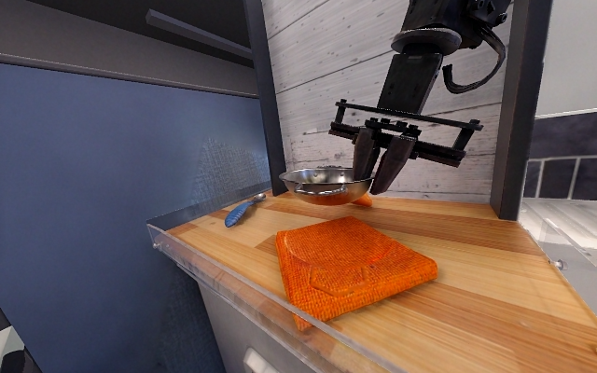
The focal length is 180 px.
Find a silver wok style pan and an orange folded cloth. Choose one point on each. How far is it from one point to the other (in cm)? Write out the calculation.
Silver wok style pan: pixel (333, 177), depth ≈ 22.3 cm
Orange folded cloth: pixel (320, 267), depth ≈ 13.5 cm
Difference across the image ≈ 7.7 cm
Depth difference = 22.3 - 13.5 = 8.8 cm
Total distance = sqrt(difference across the image^2 + depth difference^2) = sqrt(7.7^2 + 8.8^2) = 11.7 cm
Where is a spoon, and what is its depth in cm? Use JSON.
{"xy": [229, 219], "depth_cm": 25.4}
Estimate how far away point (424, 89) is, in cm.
11.6
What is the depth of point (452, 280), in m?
0.12
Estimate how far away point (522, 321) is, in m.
0.09
